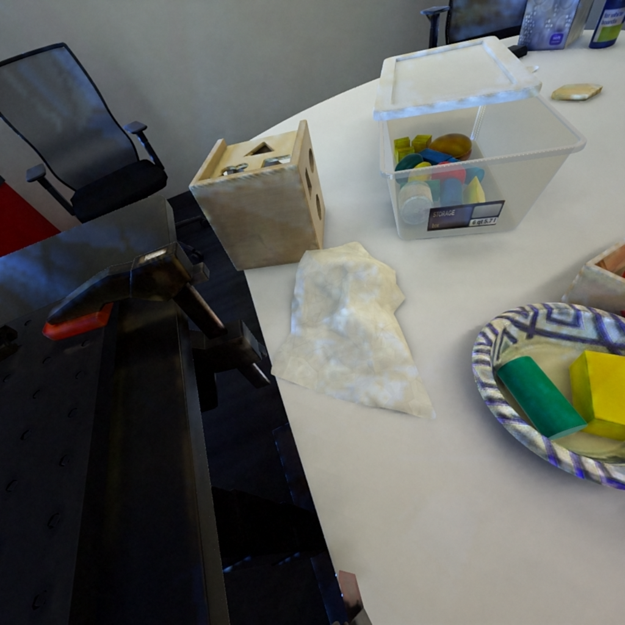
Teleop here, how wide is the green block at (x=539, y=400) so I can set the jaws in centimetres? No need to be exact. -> 3cm
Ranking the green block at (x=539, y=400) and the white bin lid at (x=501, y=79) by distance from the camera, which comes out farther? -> The white bin lid
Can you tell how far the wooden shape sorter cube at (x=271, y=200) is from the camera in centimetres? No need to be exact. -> 36cm
